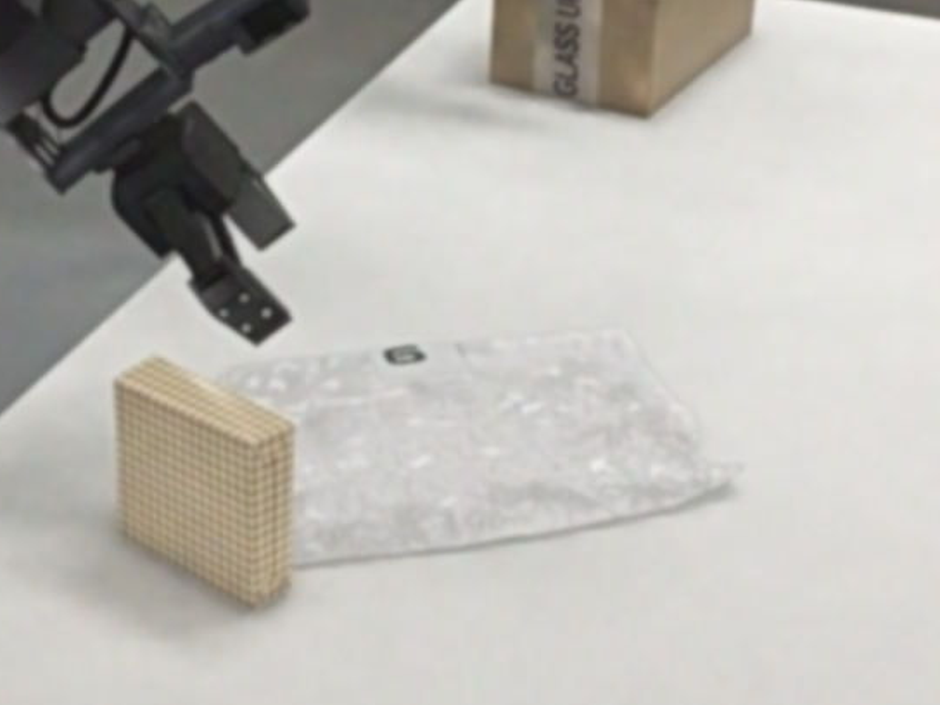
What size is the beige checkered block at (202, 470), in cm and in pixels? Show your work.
True span ≈ 10.8 cm
Edge pixels: (200, 582), (205, 378)
Span in pixels = √((205 − 200)² + (582 − 378)²) = 204 px
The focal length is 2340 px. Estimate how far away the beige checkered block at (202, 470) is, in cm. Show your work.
Depth = focal length × true span / span in pixels = 2340 × 10.8 / 204 = 123.9 cm
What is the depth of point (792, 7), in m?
2.03
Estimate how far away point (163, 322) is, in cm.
148.1
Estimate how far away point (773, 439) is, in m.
1.37
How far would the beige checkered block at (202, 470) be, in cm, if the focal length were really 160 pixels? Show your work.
Depth = focal length × true span / span in pixels = 160 × 10.8 / 204 = 8.5 cm
